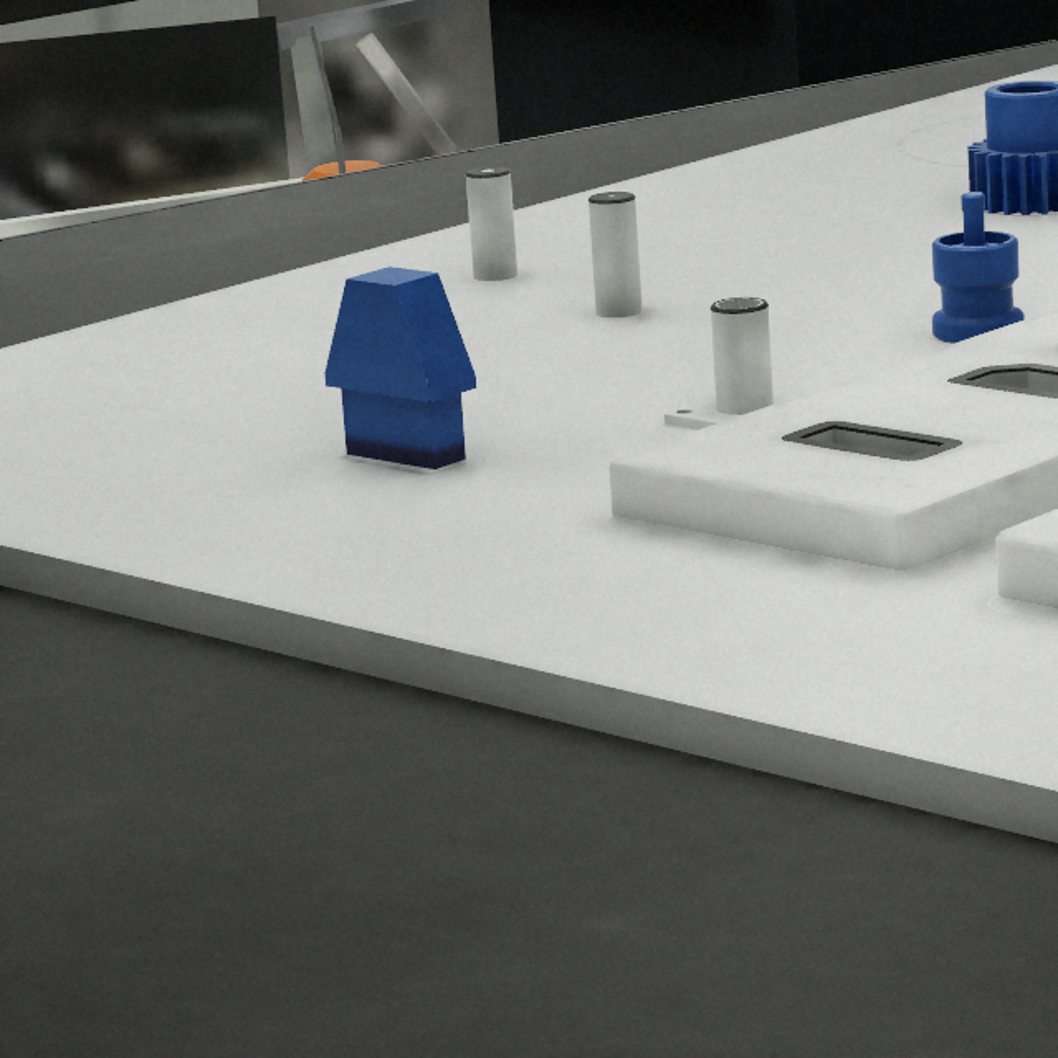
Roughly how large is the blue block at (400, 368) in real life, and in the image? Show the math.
Real size ≈ 2.8 cm
Opposite edges: (388, 460), (415, 269)
Size in the image = √((415 - 388)² + (460 - 269)²) = 193 px
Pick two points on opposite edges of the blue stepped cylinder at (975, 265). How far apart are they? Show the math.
Real size ≈ 1.3 cm
Opposite edges: (932, 270), (1017, 262)
Size in the image = √((1017 - 932)² + (270 - 262)²) = 85 px
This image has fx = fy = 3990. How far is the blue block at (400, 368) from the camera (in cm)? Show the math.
Depth = focal length · real size / size in the image = 3990 · 2.8 / 193 = 57.9 cm
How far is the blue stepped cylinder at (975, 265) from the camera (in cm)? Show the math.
Depth = focal length · real size / size in the image = 3990 · 1.3 / 85 = 61.0 cm
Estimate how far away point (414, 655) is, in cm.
48.4
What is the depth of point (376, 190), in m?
0.797
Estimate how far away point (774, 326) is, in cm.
63.1
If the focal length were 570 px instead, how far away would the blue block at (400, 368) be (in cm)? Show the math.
Depth = focal length · real size / size in the image = 570 · 2.8 / 193 = 8.3 cm
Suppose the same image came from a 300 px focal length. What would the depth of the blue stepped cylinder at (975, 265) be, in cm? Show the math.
Depth = focal length · real size / size in the image = 300 · 1.3 / 85 = 4.6 cm
